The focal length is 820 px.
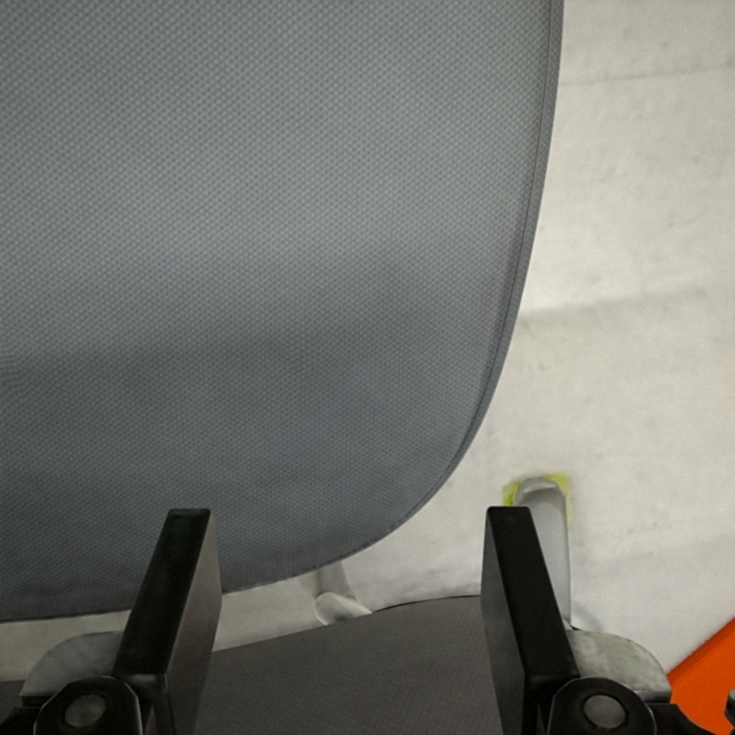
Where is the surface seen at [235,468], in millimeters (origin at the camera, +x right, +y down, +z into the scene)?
(-64, 49, 398)

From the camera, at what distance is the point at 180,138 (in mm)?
329

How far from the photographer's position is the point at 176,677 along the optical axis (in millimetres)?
111

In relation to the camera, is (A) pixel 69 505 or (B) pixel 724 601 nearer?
(A) pixel 69 505

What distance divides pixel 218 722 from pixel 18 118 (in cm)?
26.2

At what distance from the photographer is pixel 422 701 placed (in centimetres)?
32.7

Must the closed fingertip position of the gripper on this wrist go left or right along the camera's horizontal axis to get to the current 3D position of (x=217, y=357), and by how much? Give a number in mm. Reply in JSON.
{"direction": "left", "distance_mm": 65}

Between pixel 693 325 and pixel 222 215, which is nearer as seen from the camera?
pixel 222 215

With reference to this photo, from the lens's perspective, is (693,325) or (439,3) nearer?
(439,3)

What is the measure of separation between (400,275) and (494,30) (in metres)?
0.107

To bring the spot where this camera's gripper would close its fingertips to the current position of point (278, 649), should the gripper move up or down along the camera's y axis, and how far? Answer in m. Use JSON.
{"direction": "down", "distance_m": 0.111}

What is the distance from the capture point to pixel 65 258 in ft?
1.126

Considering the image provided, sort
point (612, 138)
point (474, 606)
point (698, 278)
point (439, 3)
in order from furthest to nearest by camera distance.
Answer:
1. point (698, 278)
2. point (612, 138)
3. point (474, 606)
4. point (439, 3)

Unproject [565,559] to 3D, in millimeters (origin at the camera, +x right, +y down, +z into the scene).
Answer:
(267, 259, 1108)

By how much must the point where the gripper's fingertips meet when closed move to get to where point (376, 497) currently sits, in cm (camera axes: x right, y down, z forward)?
(0.8, 3.7, 27.8)

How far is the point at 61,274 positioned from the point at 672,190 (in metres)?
0.811

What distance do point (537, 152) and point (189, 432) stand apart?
0.203m

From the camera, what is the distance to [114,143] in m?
0.326

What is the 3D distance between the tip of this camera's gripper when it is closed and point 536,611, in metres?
0.040

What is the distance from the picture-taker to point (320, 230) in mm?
353

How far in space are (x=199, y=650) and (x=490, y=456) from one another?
972 mm

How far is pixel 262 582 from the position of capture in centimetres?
44.7

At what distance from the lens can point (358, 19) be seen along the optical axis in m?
0.316

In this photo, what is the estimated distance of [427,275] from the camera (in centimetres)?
36.8

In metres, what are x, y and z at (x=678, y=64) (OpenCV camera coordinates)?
(0.345, -0.336, 0.910)

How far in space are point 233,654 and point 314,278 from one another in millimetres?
199

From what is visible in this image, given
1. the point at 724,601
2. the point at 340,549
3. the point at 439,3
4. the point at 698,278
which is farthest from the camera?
the point at 724,601
